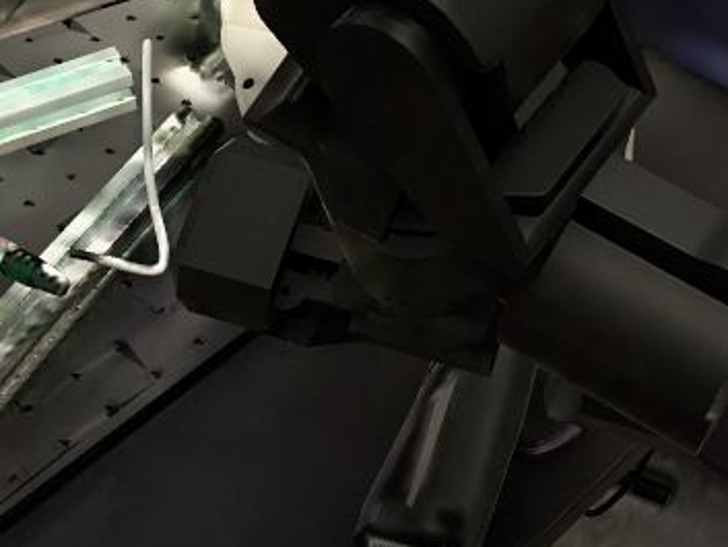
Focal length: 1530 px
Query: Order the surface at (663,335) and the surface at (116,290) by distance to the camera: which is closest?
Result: the surface at (663,335)
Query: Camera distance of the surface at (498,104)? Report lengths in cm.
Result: approximately 35.2 centimeters
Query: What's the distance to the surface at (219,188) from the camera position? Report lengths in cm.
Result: approximately 52.7 centimeters
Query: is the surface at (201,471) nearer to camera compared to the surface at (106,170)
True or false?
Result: true
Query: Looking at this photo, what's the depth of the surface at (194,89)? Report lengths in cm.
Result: approximately 80.9 centimeters
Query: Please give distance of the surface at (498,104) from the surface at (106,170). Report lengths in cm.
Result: approximately 44.8 centimeters
